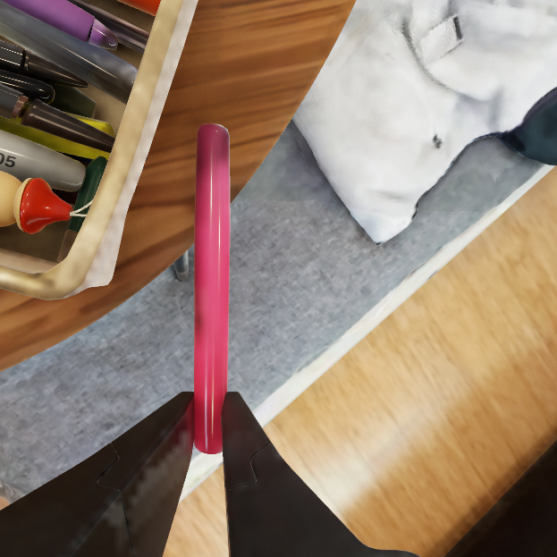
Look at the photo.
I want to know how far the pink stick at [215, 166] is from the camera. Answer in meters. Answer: approximately 0.126 meters
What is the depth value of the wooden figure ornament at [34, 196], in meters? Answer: approximately 0.129 meters
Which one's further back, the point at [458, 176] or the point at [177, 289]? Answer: the point at [458, 176]
